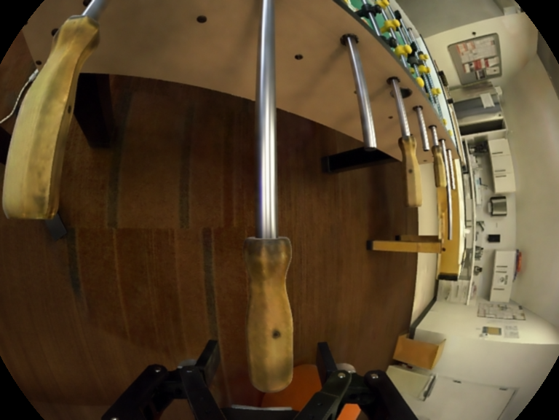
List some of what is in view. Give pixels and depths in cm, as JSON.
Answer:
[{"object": "foosball rod", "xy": [46, 170], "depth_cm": 5.9}]

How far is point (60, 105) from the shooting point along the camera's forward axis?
0.06 m

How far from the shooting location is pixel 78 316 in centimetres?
53.5

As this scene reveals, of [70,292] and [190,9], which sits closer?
[190,9]

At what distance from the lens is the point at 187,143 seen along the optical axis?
880 millimetres

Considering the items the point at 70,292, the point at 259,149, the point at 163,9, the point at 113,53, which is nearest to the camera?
the point at 259,149

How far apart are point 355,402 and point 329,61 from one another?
0.43 meters

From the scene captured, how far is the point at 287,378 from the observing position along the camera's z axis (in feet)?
0.42

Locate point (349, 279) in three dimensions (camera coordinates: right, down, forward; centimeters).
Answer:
(53.3, 52.8, 153.3)

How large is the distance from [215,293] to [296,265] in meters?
0.50

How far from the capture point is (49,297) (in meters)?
0.46

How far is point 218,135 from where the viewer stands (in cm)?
97.2

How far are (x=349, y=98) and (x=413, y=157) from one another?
209 mm

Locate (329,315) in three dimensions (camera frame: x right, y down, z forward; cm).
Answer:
(35.2, 74.4, 138.5)

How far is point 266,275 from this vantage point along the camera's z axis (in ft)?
0.43

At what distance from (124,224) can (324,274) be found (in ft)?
3.88

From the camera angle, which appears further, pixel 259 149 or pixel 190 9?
pixel 190 9

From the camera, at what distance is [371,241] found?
1.66 m
